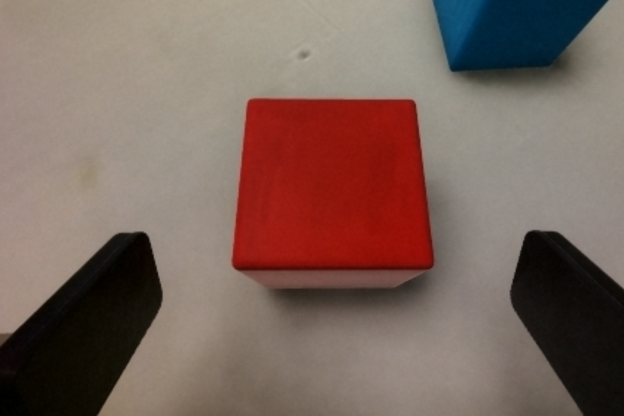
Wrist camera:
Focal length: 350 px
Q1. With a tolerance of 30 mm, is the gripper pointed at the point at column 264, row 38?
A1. No.

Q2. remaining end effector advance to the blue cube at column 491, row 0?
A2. It's 64 mm.

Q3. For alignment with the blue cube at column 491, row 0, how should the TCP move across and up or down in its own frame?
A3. Go 59 mm right and 61 mm up.

